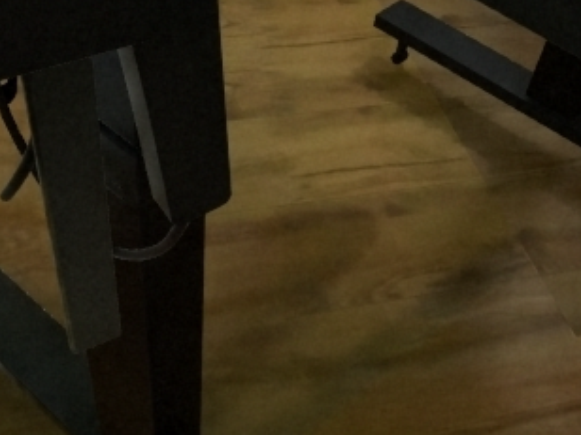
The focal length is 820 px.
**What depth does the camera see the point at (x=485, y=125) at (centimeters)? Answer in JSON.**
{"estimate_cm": 125.7}

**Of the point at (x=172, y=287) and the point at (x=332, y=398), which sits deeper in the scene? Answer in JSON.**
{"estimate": "point at (x=332, y=398)"}

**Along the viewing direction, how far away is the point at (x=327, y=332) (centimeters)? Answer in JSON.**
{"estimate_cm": 96.6}

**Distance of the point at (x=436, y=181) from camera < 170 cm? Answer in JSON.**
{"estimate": true}

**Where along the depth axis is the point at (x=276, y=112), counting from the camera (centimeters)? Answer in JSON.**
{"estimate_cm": 123.3}

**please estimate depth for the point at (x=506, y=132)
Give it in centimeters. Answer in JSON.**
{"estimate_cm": 125.0}

